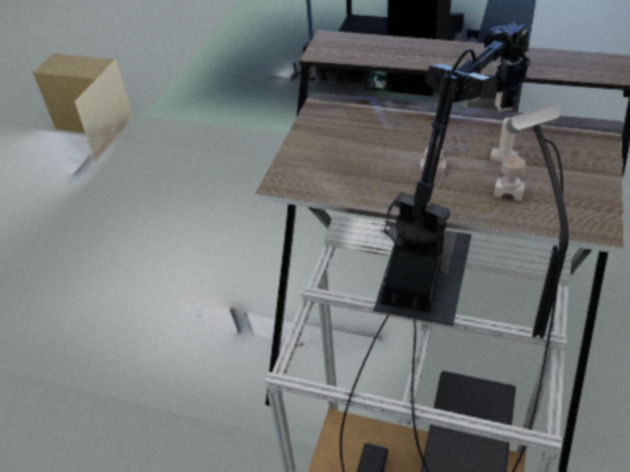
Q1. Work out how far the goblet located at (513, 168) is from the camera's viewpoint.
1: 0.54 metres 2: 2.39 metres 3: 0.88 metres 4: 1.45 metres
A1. 4

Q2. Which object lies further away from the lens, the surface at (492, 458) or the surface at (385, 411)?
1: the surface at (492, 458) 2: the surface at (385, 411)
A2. 1

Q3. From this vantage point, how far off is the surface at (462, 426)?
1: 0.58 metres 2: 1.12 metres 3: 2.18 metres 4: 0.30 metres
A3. 2

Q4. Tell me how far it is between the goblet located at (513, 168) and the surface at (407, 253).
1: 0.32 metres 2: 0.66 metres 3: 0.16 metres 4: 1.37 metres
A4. 1

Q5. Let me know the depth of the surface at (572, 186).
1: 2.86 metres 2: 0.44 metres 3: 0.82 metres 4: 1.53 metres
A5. 4

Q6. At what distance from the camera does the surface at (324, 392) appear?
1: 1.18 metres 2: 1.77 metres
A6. 1

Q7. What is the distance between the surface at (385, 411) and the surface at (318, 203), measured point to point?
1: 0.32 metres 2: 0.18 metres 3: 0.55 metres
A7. 3

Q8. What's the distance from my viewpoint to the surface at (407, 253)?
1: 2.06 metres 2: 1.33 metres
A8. 2

